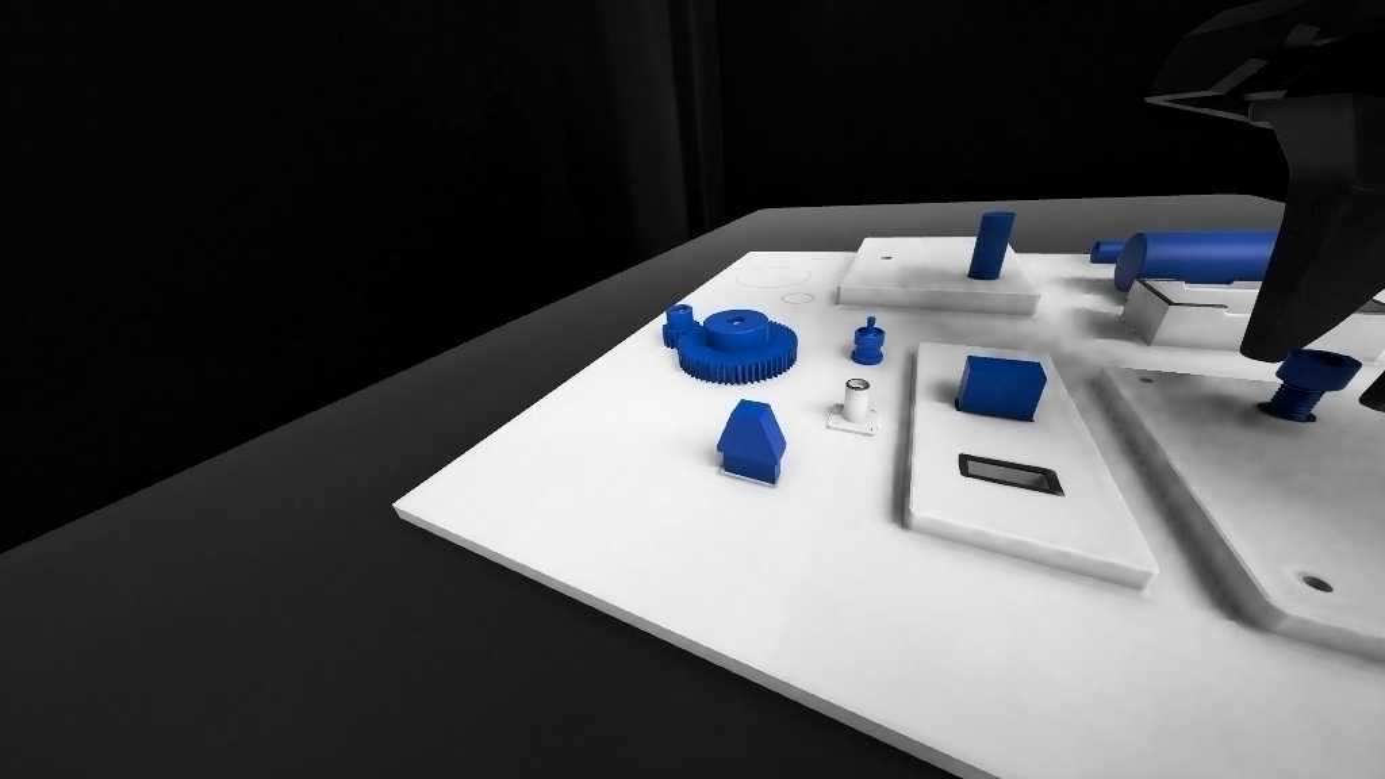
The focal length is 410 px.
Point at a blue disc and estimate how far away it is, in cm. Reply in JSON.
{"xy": [764, 355], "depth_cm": 19.7}
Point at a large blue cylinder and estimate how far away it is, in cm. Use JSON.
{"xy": [1159, 261], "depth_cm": 22.7}
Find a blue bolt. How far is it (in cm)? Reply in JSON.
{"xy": [1313, 382], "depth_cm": 12.2}
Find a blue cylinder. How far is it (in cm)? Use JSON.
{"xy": [990, 235], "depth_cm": 23.8}
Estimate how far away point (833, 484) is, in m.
0.134
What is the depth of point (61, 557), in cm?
14.6
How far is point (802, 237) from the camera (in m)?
0.503
